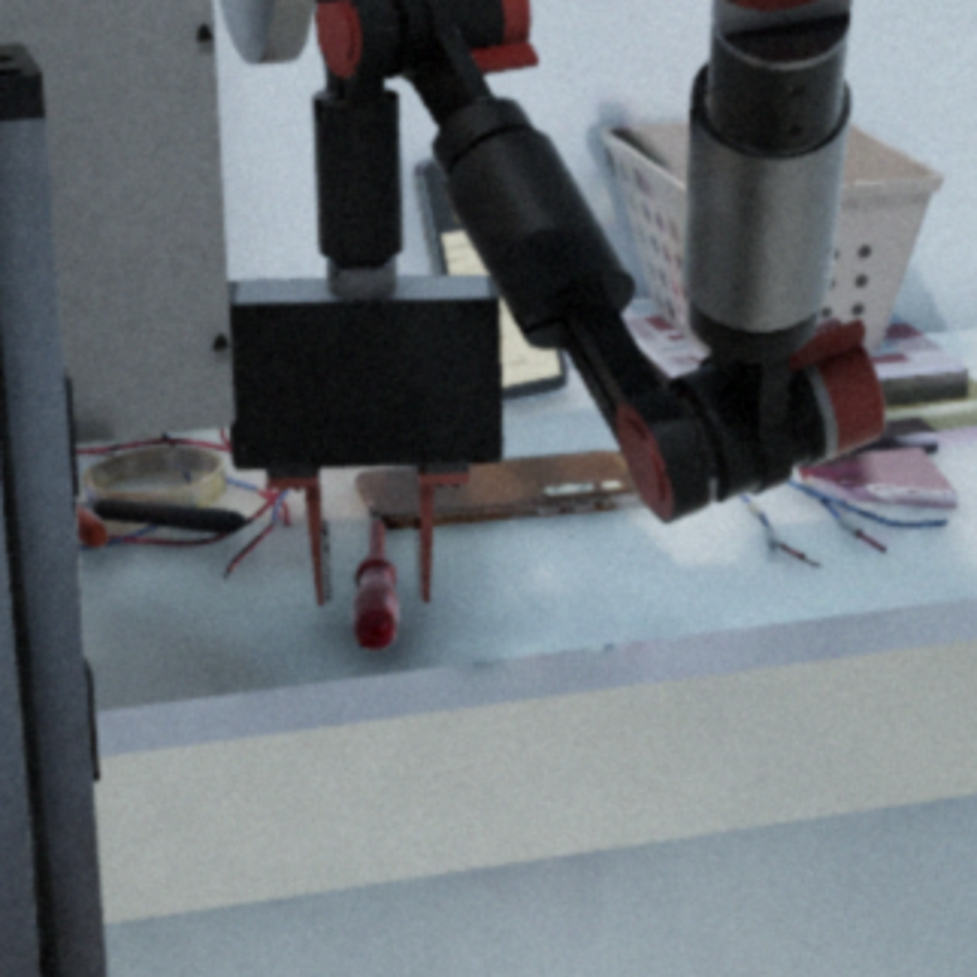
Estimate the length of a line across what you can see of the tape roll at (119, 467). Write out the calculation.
Real size ~ 8.7 cm
Edges: (81, 477), (226, 477)
Size in the image = 226 - 81 = 145 px
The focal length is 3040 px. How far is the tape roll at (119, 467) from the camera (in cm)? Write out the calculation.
Depth = focal length * real size / size in the image = 3040 * 8.7 / 145 = 182.4 cm
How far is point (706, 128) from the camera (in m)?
1.237
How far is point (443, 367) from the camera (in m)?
1.552
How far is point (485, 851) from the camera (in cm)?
207.4
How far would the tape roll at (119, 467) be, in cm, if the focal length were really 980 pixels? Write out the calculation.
Depth = focal length * real size / size in the image = 980 * 8.7 / 145 = 58.8 cm
